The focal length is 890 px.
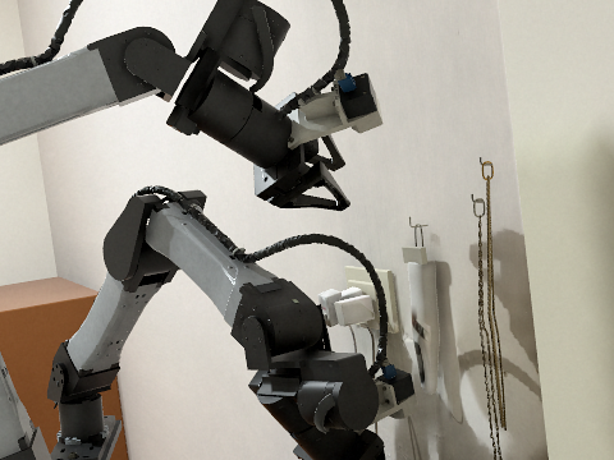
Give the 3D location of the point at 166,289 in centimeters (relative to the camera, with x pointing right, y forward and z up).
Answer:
(-31.7, 200.1, -13.5)

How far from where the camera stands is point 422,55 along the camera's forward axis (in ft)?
3.131

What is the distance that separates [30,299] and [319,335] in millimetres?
1958

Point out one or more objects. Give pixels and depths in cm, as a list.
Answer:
- white wall adapter (362, 304): 109.1 cm

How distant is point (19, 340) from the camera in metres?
2.506

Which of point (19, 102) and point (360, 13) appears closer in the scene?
point (19, 102)

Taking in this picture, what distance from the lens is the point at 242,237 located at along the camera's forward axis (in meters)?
1.512

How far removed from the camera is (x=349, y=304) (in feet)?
3.547

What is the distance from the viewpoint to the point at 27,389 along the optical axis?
8.257ft

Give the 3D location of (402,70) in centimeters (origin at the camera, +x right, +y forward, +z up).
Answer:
(10.6, 99.4, 17.7)

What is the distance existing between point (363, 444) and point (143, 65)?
1.487 feet

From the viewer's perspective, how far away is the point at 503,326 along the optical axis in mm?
897

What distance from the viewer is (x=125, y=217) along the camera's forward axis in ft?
3.429

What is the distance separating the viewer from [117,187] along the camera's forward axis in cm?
230.1

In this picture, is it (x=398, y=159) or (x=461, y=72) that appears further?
(x=398, y=159)

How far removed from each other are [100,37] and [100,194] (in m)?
0.477

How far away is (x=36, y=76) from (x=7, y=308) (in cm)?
190.8
